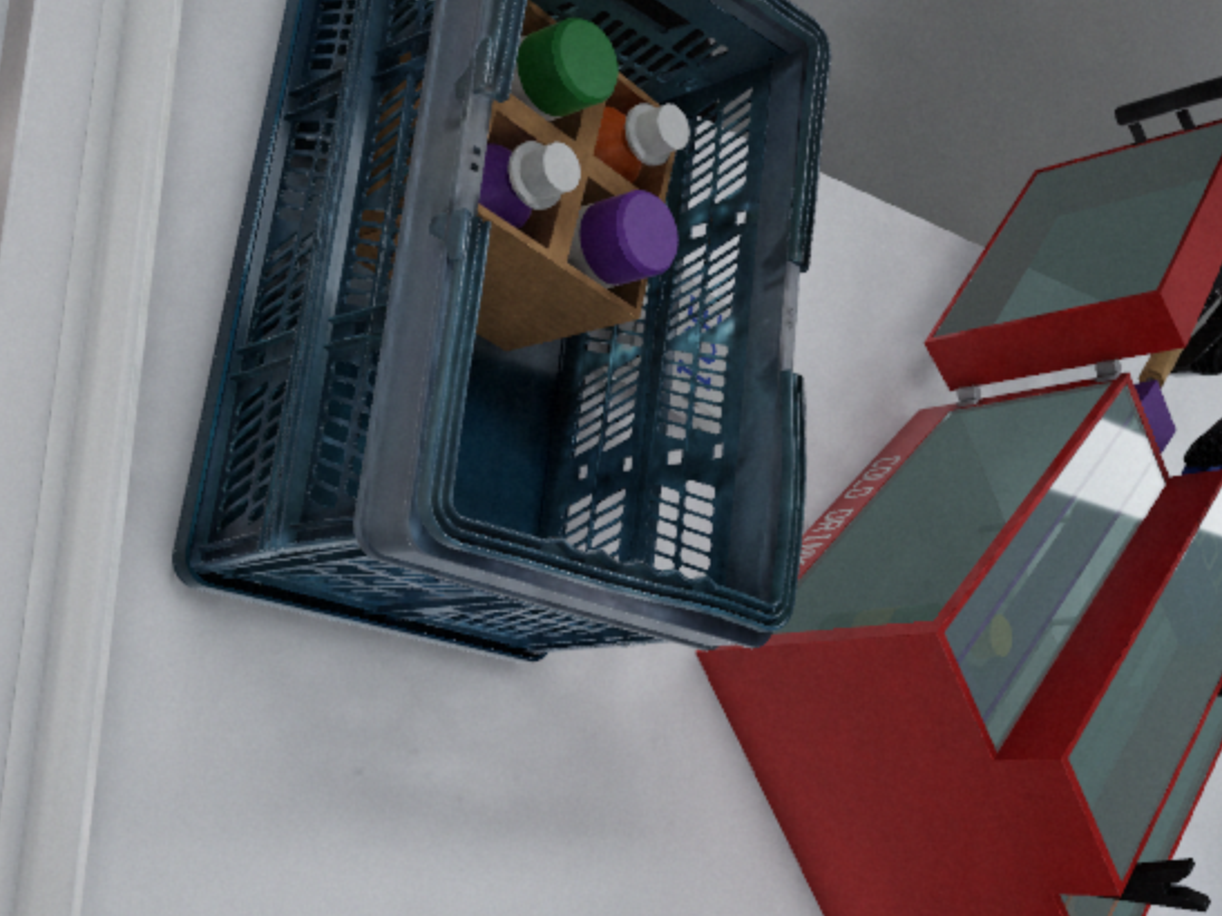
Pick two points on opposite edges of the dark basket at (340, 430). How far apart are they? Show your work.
Physical size: about 24.8 cm
Edges: (248, 187), (797, 301)
Size in pixels = sqrt((797 - 248)^2 + (301 - 187)^2) = 561 px
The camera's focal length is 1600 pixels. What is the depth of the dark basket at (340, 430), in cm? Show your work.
Depth = focal length * physical size / size in pixels = 1600 * 24.8 / 561 = 70.7 cm
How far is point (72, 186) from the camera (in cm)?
64.5
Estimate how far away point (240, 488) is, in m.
0.645
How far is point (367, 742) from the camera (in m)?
0.706
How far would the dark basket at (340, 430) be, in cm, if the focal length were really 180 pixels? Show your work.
Depth = focal length * physical size / size in pixels = 180 * 24.8 / 561 = 8.0 cm
